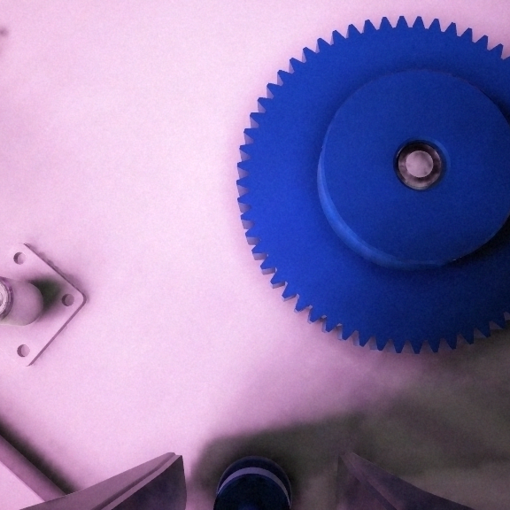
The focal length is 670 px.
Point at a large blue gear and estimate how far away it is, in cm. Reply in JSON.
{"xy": [434, 80], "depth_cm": 11.2}
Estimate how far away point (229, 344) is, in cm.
12.7
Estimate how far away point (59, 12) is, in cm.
13.5
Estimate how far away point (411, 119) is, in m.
0.11
